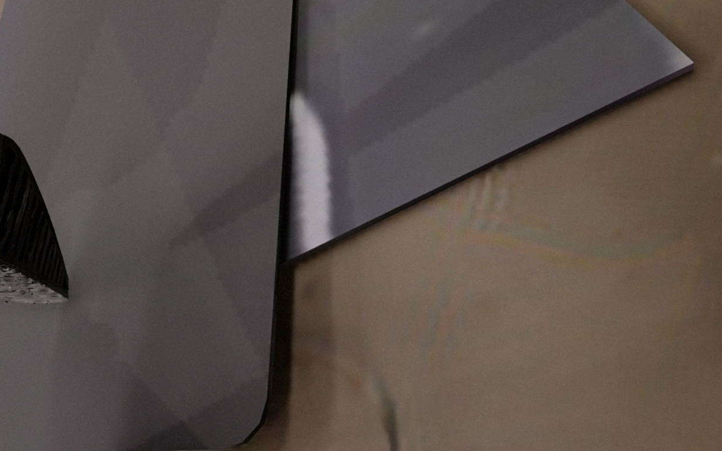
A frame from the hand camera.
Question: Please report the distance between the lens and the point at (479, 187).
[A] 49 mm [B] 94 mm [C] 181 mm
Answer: C

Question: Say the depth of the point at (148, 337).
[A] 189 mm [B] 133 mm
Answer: A

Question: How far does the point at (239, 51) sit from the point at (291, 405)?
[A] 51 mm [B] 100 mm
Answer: B

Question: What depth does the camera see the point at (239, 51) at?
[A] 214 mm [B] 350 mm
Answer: A

